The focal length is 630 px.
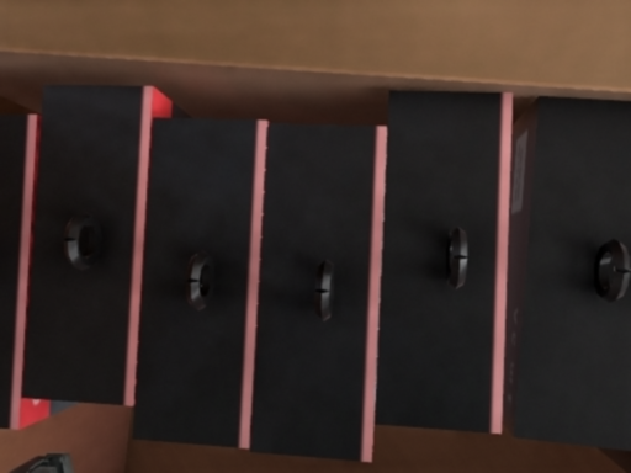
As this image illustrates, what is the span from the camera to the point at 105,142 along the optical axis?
151 millimetres

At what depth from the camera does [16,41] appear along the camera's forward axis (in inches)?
5.68

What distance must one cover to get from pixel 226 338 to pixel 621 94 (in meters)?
0.102

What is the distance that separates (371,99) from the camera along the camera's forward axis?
0.158 metres

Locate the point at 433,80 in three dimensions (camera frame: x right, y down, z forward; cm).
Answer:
(2.6, -3.4, 13.8)

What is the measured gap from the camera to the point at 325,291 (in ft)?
0.430

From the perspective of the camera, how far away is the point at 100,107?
5.95 inches

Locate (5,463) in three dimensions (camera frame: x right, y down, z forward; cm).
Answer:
(-10.8, 7.9, 22.0)

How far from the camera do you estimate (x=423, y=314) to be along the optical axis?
140mm

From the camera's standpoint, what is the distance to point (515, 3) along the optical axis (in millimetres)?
115

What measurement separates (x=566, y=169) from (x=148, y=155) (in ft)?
0.314

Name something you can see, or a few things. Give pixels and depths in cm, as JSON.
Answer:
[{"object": "black box", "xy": [217, 274], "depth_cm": 14.6}]

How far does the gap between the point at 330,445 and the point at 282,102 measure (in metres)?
0.089

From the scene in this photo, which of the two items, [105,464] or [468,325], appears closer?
[468,325]

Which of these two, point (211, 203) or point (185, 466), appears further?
point (185, 466)

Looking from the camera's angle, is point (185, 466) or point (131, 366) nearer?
point (131, 366)

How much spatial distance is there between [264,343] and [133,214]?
4.3 centimetres

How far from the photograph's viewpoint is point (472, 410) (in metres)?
0.138
